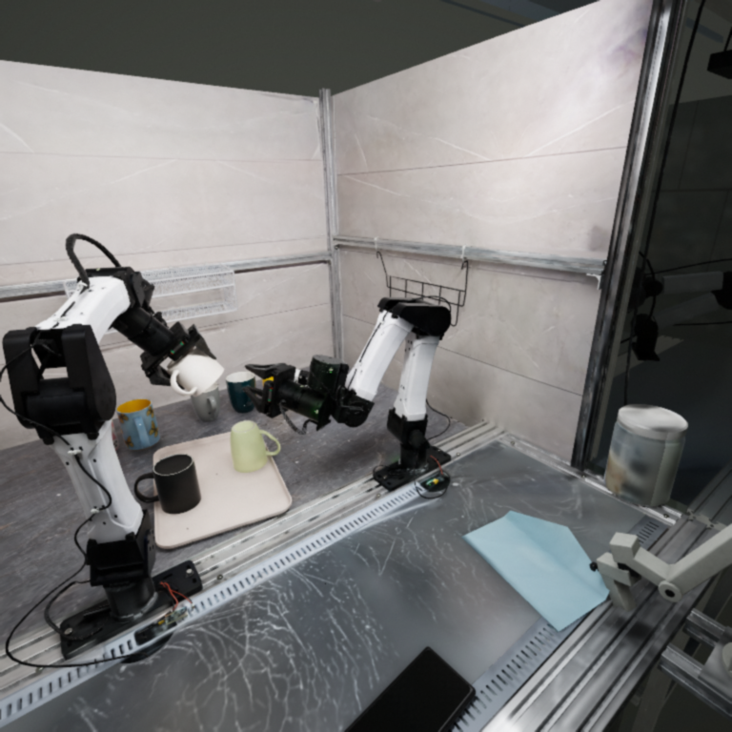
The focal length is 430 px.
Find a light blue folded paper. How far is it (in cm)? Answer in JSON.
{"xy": [522, 544], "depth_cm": 79.4}
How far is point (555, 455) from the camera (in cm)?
106.8
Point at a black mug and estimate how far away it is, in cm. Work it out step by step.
Location: (170, 468)
Edges: (160, 459), (172, 513)
Apparent span = √((172 - 160)² + (513 - 459)²) = 55 px
True span ≈ 11.5 cm
Depth = focal length × true span / apparent span = 430 × 11.5 / 55 = 89.9 cm
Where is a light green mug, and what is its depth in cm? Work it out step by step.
Location: (251, 442)
Edges: (230, 446), (279, 446)
Apparent span = 279 - 230 = 49 px
True span ≈ 11.9 cm
Depth = focal length × true span / apparent span = 430 × 11.9 / 49 = 104.4 cm
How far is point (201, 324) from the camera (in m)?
1.425
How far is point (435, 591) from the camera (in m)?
0.708
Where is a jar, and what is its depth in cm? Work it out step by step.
Location: (657, 432)
Edges: (632, 503), (656, 406)
Apparent span = √((656 - 632)² + (503 - 406)²) = 100 px
True span ≈ 20.8 cm
Depth = focal length × true span / apparent span = 430 × 20.8 / 100 = 89.4 cm
